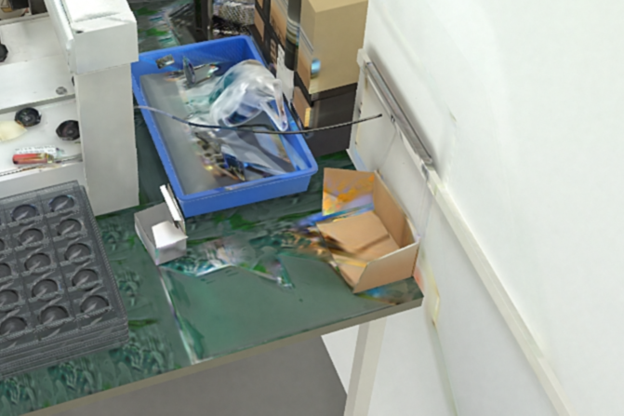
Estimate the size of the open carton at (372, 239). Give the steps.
Actual size ≈ 25.8 cm
Edges: (335, 168), (394, 281)
Size in the image = sqrt((394 - 335)^2 + (281 - 168)^2) = 127 px
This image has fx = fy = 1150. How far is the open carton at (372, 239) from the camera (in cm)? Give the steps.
Depth = focal length * actual size / size in the image = 1150 * 25.8 / 127 = 233.6 cm
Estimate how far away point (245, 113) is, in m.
2.403
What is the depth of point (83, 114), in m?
2.068
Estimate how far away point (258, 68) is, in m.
2.421
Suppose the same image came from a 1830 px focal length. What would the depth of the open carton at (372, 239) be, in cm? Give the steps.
Depth = focal length * actual size / size in the image = 1830 * 25.8 / 127 = 371.8 cm
